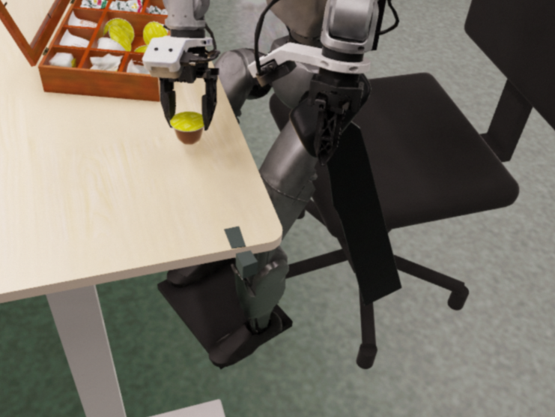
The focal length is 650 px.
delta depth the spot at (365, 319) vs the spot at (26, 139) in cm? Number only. 56.2
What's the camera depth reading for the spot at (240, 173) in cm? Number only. 100.0
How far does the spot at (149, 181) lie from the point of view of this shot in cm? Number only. 97.6
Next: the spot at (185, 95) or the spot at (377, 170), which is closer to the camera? spot at (185, 95)
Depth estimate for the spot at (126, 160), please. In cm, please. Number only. 100.5
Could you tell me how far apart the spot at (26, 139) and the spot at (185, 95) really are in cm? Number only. 26.8
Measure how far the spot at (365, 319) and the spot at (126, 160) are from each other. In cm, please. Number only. 81.0
